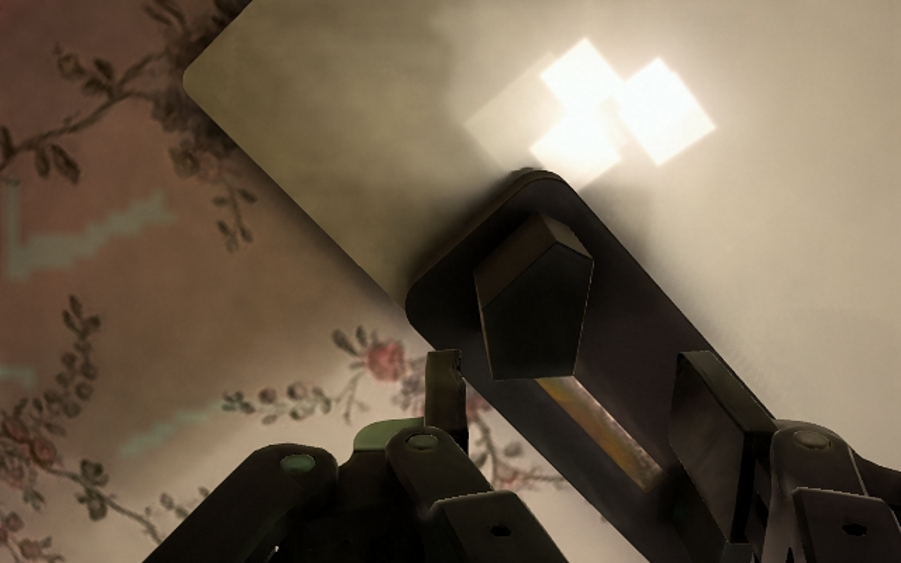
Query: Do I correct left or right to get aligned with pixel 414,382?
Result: left
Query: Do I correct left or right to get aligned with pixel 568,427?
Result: right
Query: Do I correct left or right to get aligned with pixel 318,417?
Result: left
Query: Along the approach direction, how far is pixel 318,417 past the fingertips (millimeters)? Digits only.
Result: 82
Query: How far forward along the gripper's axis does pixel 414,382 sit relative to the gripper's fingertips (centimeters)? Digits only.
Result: 8.6
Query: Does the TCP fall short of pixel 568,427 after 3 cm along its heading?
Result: yep
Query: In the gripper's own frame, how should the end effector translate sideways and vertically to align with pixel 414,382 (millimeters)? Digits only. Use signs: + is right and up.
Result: -33, -37
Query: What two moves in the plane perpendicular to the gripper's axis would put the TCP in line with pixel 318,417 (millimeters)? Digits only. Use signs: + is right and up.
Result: -65, -47
